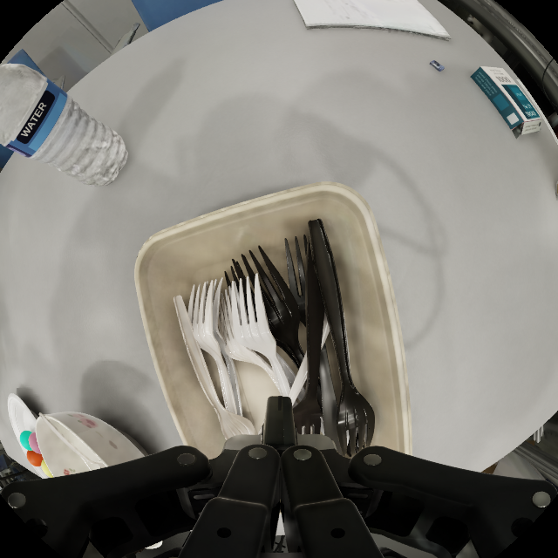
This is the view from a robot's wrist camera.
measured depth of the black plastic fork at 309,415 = 0.157 meters
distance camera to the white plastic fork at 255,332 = 0.141 meters
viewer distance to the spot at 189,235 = 0.142 meters
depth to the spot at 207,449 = 0.143 meters
